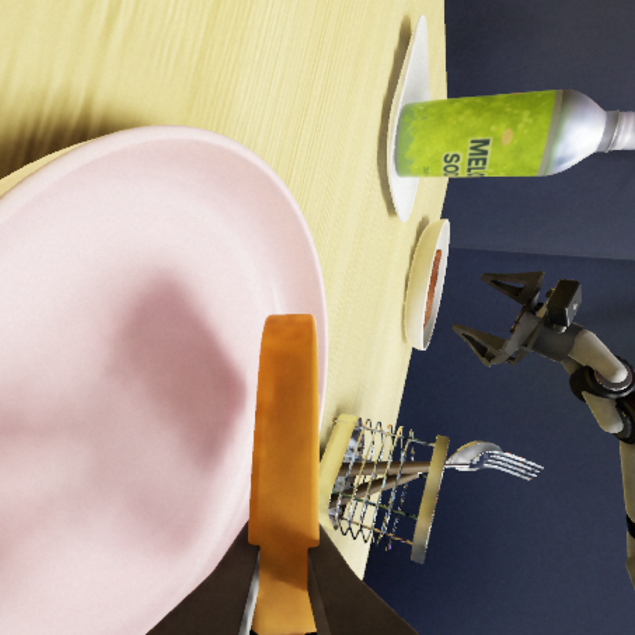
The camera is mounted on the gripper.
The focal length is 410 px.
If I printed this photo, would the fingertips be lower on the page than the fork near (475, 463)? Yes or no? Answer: yes
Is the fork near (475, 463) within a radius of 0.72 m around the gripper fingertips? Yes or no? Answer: yes
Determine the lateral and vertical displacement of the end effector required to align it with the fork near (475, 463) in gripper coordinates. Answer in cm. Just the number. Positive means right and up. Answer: (18.0, -14.2)
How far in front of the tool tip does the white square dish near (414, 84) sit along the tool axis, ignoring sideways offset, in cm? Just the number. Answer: 38.7
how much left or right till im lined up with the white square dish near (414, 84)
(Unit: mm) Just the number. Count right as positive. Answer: 126
